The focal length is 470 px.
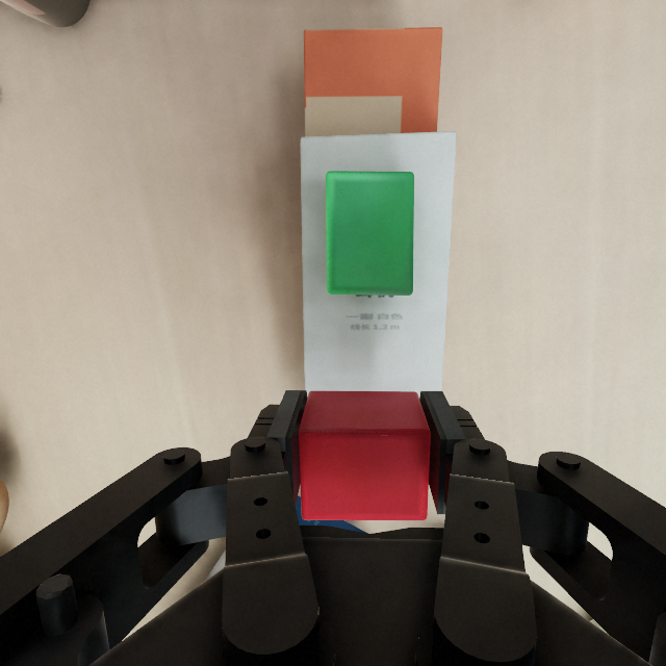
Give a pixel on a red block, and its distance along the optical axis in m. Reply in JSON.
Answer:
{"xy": [360, 434], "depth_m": 0.135}

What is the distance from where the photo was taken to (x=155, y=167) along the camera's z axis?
29.2cm

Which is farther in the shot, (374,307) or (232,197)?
(232,197)

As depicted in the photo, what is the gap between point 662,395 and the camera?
0.320 m

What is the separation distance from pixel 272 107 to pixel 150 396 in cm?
21.0

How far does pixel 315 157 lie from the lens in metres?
0.181

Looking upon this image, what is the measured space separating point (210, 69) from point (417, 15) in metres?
0.123

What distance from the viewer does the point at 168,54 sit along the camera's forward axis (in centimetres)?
27.4

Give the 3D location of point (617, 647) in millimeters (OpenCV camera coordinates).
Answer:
(38, 42, 63)

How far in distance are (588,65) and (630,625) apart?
290mm

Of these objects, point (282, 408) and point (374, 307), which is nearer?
point (282, 408)

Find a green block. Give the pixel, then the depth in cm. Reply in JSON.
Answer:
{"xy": [354, 263], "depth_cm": 15.1}

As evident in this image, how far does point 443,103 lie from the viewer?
276 millimetres

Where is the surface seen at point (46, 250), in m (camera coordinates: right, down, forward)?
(-0.189, -0.054, 0.309)

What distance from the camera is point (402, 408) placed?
0.150m

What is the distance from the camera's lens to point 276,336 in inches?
12.55

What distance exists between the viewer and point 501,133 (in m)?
0.279

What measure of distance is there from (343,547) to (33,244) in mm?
316

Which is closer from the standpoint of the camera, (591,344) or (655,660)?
(655,660)
